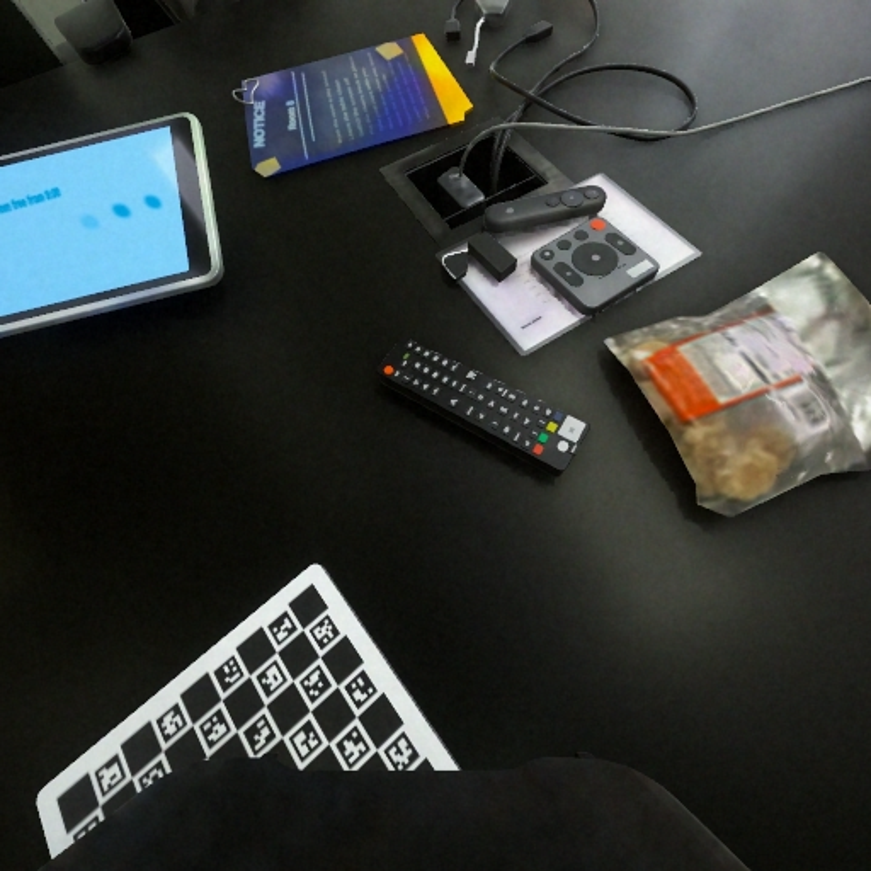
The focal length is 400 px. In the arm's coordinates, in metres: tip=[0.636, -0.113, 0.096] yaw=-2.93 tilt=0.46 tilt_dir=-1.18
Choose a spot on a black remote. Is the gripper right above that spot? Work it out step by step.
Black remote: at (548, 439)
Going straight down, the gripper lands at: (451, 688)
Gap right in the image ≈ 0.072 m
Gap up in the image ≈ 0.153 m
Image right, in the arm's axes = (cos(yaw), sin(yaw)) = (cos(-2.93), sin(-2.93)) = (-0.978, -0.210)
Image up, in the arm's axes = (-sin(yaw), cos(yaw)) = (0.210, -0.978)
Move = gap right × image right + gap up × image up = 0.072 × (-0.978, -0.210) + 0.153 × (0.210, -0.978) = (-0.038, -0.165) m
Goal = tip + move = (0.636, -0.113) + (-0.038, -0.165) = (0.598, -0.278) m
Length of the move = √((-0.038)² + (-0.165)²) = 0.169 m
Lined up (within 0.02 m)? 0.169 ≥ 0.02, so no
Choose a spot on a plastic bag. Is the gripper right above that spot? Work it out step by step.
Plastic bag: at (754, 426)
Going straight down, the gripper lands at: (451, 688)
Gap right in the image ≈ 0.193 m
Gap up in the image ≈ 0.149 m
Image right, in the arm's axes = (cos(yaw), sin(yaw)) = (cos(-2.93), sin(-2.93)) = (-0.978, -0.210)
Image up, in the arm's axes = (-sin(yaw), cos(yaw)) = (0.210, -0.978)
Move = gap right × image right + gap up × image up = 0.193 × (-0.978, -0.210) + 0.149 × (0.210, -0.978) = (-0.157, -0.186) m
Goal = tip + move = (0.636, -0.113) + (-0.157, -0.186) = (0.479, -0.299) m
Length of the move = √((-0.157)² + (-0.186)²) = 0.243 m
Lined up (within 0.02 m)? 0.243 ≥ 0.02, so no
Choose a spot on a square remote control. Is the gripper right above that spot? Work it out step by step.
Square remote control: at (587, 278)
Going straight down, the gripper lands at: (451, 688)
Gap right in the image ≈ 0.122 m
Gap up in the image ≈ 0.305 m
Image right, in the arm's axes = (cos(yaw), sin(yaw)) = (cos(-2.93), sin(-2.93)) = (-0.978, -0.210)
Image up, in the arm's axes = (-sin(yaw), cos(yaw)) = (0.210, -0.978)
Move = gap right × image right + gap up × image up = 0.122 × (-0.978, -0.210) + 0.305 × (0.210, -0.978) = (-0.055, -0.324) m
Goal = tip + move = (0.636, -0.113) + (-0.055, -0.324) = (0.581, -0.437) m
Length of the move = √((-0.055)² + (-0.324)²) = 0.329 m
Lined up (within 0.02 m)? 0.329 ≥ 0.02, so no
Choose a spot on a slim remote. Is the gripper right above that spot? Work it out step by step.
Slim remote: at (536, 216)
Going straight down, the gripper lands at: (451, 688)
Gap right in the image ≈ 0.087 m
Gap up in the image ≈ 0.384 m
Image right, in the arm's axes = (cos(yaw), sin(yaw)) = (cos(-2.93), sin(-2.93)) = (-0.978, -0.210)
Image up, in the arm's axes = (-sin(yaw), cos(yaw)) = (0.210, -0.978)
Move = gap right × image right + gap up × image up = 0.087 × (-0.978, -0.210) + 0.384 × (0.210, -0.978) = (-0.004, -0.394) m
Goal = tip + move = (0.636, -0.113) + (-0.004, -0.394) = (0.632, -0.507) m
Length of the move = √((-0.004)² + (-0.394)²) = 0.394 m
Lined up (within 0.02 m)? 0.394 ≥ 0.02, so no
